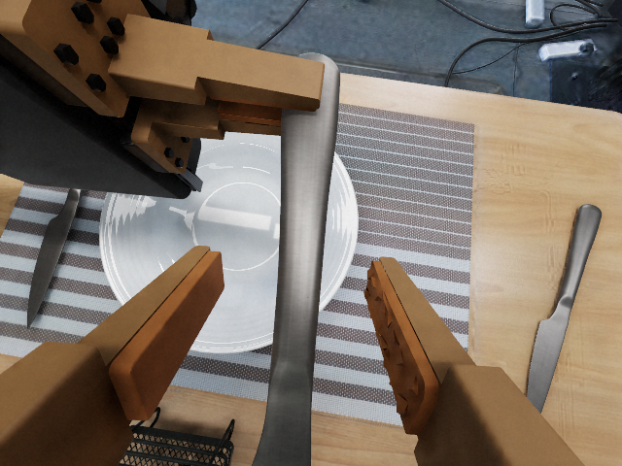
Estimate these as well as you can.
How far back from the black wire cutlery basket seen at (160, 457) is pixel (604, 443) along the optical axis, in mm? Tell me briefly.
Pixel (604, 443) sits 53 mm further back.
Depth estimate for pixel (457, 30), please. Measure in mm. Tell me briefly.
Depth: 1058 mm.
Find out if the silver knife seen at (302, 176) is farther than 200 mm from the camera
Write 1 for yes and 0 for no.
0
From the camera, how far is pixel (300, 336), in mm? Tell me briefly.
It's roughly 64 mm from the lens.
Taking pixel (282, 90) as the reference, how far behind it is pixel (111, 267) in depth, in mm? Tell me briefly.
It's 118 mm farther away.
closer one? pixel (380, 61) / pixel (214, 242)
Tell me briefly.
Going with pixel (214, 242).
